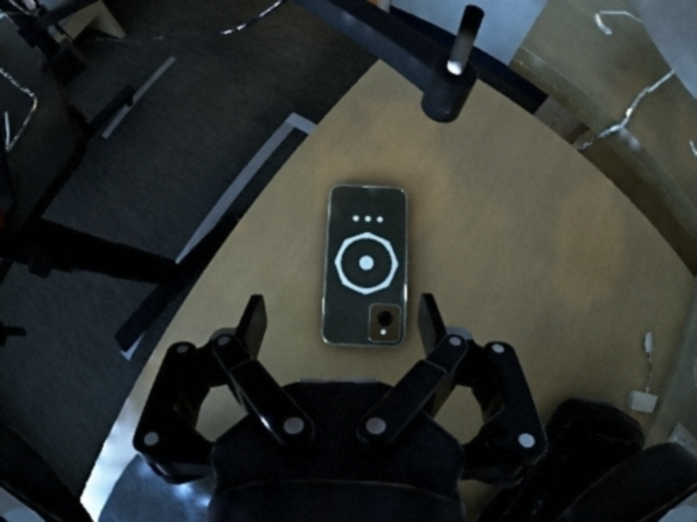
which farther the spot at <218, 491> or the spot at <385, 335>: The spot at <385, 335>
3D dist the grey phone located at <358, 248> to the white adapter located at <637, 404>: 391 mm
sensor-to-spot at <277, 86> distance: 1153 mm
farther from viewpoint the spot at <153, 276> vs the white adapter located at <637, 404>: The spot at <153, 276>
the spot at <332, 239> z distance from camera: 296 mm
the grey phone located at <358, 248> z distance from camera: 294 mm
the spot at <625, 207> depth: 311 mm
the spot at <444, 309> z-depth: 295 mm
